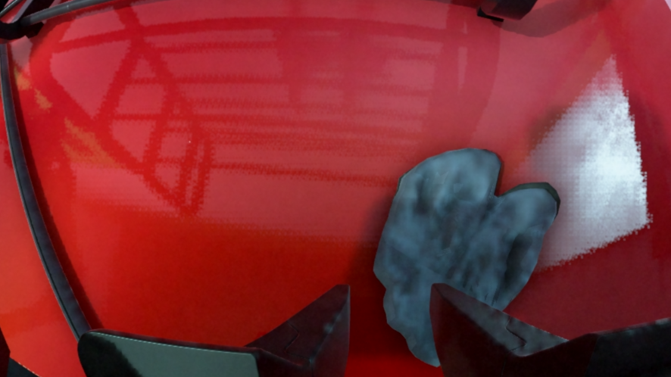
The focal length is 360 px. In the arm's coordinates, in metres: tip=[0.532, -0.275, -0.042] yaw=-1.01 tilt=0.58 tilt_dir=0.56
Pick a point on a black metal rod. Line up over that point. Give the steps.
Black metal rod: at (37, 232)
Spot straight below the gripper: (381, 308)
Offset right in the image: about -0.206 m
Offset up in the image: about 0.028 m
Image right, in the arm's axes = (cos(yaw), sin(yaw)) = (cos(-1.01), sin(-1.01)) = (0.532, -0.847)
Image up, in the arm's axes = (-sin(yaw), cos(yaw)) = (0.847, 0.532)
Move = offset right * image right + offset up * image up = -0.206 * (0.532, -0.847) + 0.028 * (0.847, 0.532) = (-0.086, 0.189) m
New position = tip + move = (0.532, -0.275) + (-0.086, 0.189) = (0.446, -0.086) m
Length of the move = sqrt((-0.086)^2 + 0.189^2) = 0.208 m
Already lined up (within 0.02 m)? 0.208 >= 0.02, so no
